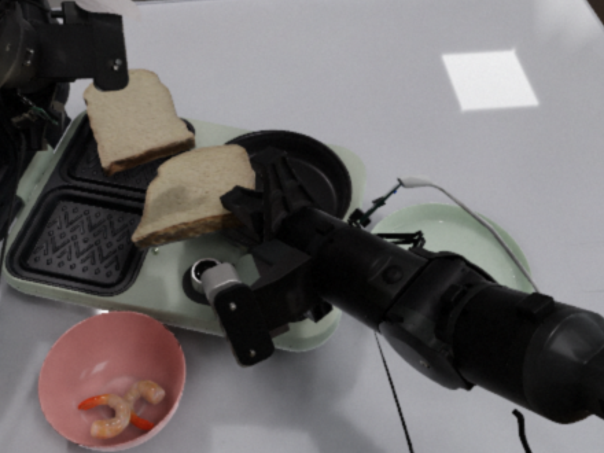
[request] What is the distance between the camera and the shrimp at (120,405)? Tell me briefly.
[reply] The camera is separated from the shrimp at (120,405) by 23.9 inches.
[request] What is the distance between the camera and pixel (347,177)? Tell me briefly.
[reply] The camera is separated from pixel (347,177) by 28.2 inches.
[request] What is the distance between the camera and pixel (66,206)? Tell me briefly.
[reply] The camera is separated from pixel (66,206) by 27.9 inches.
